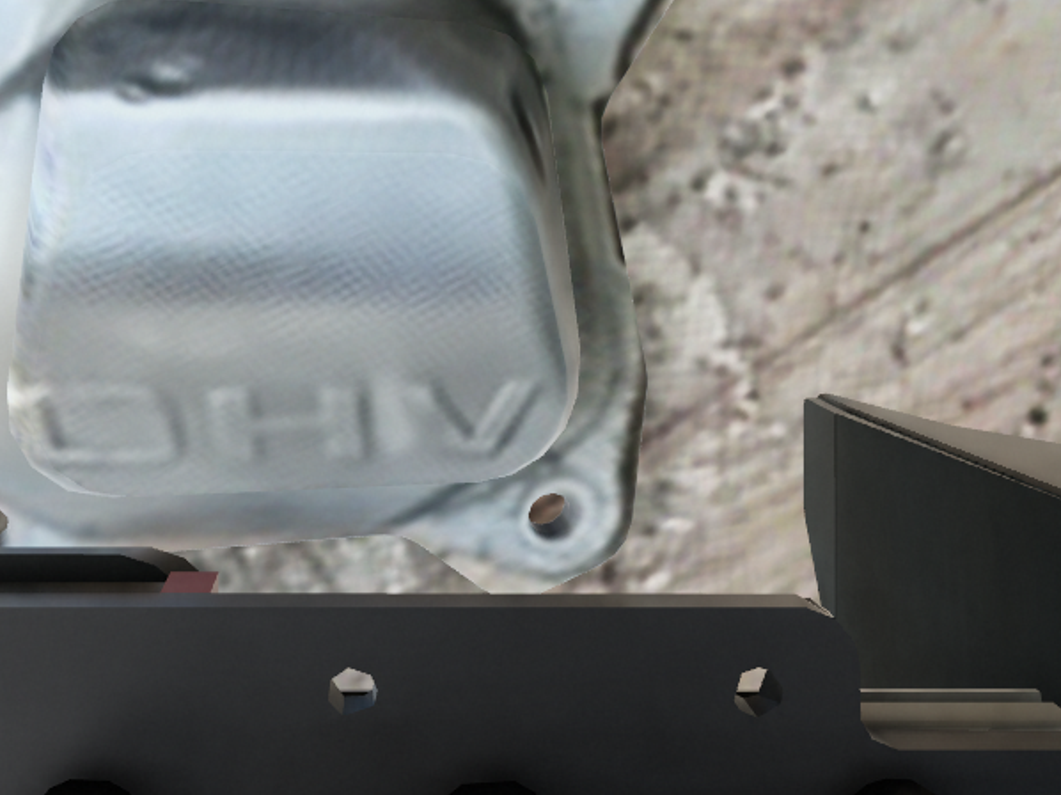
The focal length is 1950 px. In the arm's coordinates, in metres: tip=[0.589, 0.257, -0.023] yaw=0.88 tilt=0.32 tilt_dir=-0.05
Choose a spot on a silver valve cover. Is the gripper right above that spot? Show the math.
Silver valve cover: at (181, 217)
Going straight down, the gripper lands at: (286, 355)
Gap right in the picture ≈ -0.012 m
Gap up in the picture ≈ 0.019 m
Picture right, in the arm's axes = (cos(yaw), sin(yaw)) = (cos(0.88), sin(0.88)) = (0.637, 0.771)
Picture up, in the arm's axes = (-sin(yaw), cos(yaw)) = (-0.771, 0.637)
Move = gap right × picture right + gap up × picture up = -0.012 × (0.637, 0.771) + 0.019 × (-0.771, 0.637) = (-0.022, 0.003) m
Goal = tip + move = (0.589, 0.257) + (-0.022, 0.003) = (0.567, 0.260) m
Distance to move = √((-0.022)² + 0.003²) = 0.022 m
Lined up (within 0.02 m)? 0.022 ≥ 0.02, so no
